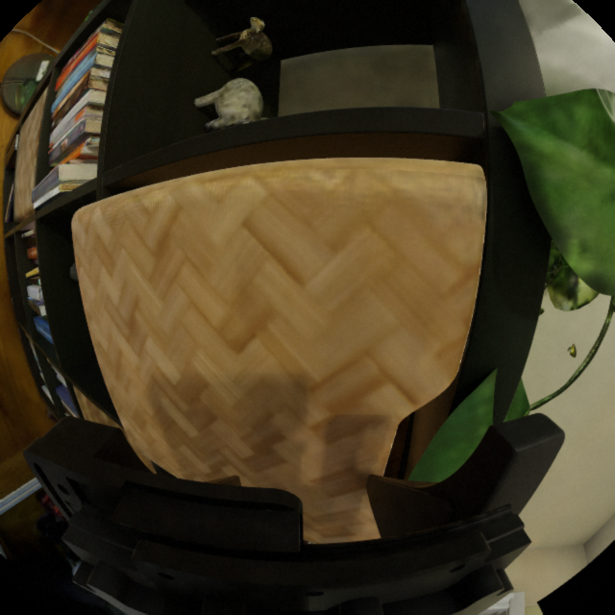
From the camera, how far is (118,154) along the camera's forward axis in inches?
9.04

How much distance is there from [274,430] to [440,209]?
0.143 meters

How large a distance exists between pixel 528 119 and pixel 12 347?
151.7 cm

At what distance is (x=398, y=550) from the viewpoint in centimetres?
3.0

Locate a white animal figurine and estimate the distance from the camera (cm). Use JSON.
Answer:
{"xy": [239, 101], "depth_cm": 29.5}

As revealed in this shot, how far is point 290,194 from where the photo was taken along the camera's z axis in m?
0.109

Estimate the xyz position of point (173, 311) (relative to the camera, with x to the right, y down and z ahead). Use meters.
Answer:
(-0.083, 0.003, 0.160)

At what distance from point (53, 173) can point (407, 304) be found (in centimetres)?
48.4

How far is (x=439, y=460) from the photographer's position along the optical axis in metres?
0.140

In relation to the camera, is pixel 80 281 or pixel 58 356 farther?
pixel 58 356

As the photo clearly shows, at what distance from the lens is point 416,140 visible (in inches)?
4.99

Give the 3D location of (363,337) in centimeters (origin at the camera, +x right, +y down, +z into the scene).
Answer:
(2.3, 1.3, 11.5)

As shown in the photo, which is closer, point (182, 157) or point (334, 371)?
point (334, 371)

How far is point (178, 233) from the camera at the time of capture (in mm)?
141

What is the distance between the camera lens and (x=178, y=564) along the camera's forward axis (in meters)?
0.022

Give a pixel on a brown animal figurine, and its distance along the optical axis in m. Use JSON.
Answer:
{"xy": [254, 42], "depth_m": 0.276}

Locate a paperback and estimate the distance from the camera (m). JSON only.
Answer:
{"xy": [106, 73], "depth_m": 0.250}

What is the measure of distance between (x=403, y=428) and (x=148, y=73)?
0.588 meters

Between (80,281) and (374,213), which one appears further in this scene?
(80,281)

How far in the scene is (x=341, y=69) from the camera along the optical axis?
1.445 feet
